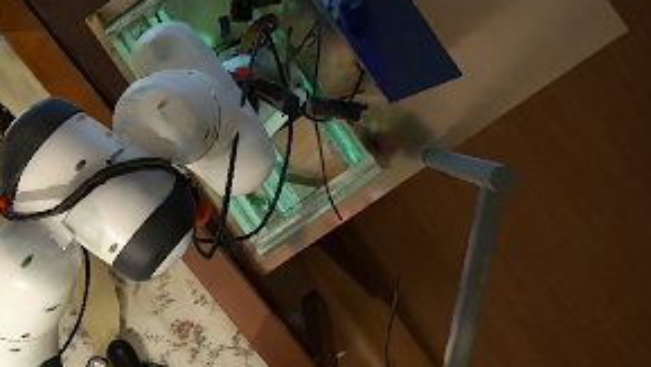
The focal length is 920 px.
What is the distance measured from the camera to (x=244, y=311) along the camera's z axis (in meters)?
1.553

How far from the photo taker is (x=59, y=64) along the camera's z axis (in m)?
1.511

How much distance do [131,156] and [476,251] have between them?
1.409ft

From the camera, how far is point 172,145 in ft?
3.037

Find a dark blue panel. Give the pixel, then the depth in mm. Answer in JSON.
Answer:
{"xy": [406, 48], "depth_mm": 1393}

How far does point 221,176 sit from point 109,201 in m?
0.317

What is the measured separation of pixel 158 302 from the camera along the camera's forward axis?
1.658 meters

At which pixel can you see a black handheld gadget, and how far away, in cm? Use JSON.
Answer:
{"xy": [125, 352], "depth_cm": 158.9}

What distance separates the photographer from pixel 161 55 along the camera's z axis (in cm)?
115.9

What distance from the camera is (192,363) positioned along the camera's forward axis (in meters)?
1.668

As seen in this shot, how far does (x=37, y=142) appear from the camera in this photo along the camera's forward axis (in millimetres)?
860

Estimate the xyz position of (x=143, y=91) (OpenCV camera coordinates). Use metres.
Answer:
(-0.186, -0.094, 0.923)

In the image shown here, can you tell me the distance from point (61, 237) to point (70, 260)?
0.079 ft

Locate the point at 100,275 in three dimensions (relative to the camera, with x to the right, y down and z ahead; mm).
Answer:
(-400, 166, 1602)

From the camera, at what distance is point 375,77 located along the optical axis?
139.3 cm
